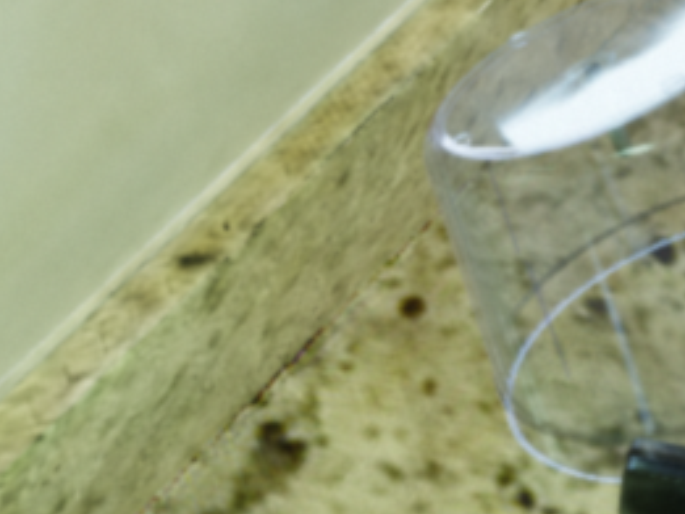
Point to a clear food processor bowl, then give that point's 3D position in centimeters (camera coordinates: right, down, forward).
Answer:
[618,276], at (7.3, 0.5, 39.2)

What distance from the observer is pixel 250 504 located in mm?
511

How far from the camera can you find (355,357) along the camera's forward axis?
54.1 centimetres

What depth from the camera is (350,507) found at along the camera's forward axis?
20.08 inches

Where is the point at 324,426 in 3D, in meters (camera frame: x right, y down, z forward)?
(-0.007, 0.062, 0.527)

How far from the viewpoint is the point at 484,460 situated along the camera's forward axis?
1.701 ft

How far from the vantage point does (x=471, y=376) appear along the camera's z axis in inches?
21.11

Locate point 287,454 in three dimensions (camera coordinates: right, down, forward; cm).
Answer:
(-2.0, 7.2, 52.1)

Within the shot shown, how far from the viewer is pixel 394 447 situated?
522 mm

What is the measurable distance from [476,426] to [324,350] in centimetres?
6.4

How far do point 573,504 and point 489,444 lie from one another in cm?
3.6

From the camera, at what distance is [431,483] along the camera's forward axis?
0.514m

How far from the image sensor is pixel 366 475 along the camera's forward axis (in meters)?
0.516
